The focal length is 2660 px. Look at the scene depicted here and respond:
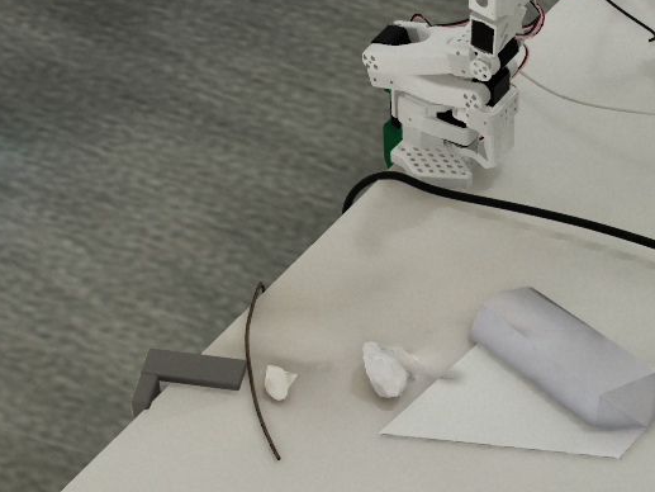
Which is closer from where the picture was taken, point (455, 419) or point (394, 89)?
point (455, 419)

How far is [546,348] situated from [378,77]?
361 mm

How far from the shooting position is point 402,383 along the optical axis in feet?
7.973

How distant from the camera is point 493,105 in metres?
2.568

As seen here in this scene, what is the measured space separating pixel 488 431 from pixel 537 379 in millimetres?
74

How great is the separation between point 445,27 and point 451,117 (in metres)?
0.092

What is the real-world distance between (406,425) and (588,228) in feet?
0.967

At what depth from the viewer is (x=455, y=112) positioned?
8.590 ft

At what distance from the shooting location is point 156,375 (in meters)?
2.464

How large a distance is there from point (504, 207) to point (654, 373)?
27.9cm

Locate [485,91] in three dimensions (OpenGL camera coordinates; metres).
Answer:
(0.151, 0.147, -2.549)

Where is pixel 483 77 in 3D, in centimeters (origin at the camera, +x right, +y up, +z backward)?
(14.7, 15.9, -252.0)

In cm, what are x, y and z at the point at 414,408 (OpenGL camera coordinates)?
(8.0, -14.8, -242.7)

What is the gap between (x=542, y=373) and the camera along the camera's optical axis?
7.964 ft

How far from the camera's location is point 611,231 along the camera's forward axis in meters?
2.552

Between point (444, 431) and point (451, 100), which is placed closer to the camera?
point (444, 431)

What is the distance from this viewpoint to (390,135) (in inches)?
108.76

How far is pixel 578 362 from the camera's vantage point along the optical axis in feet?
7.899

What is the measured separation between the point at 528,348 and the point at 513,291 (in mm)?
68

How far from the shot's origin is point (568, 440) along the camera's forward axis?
2.391 metres

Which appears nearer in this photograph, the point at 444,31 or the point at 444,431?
the point at 444,431
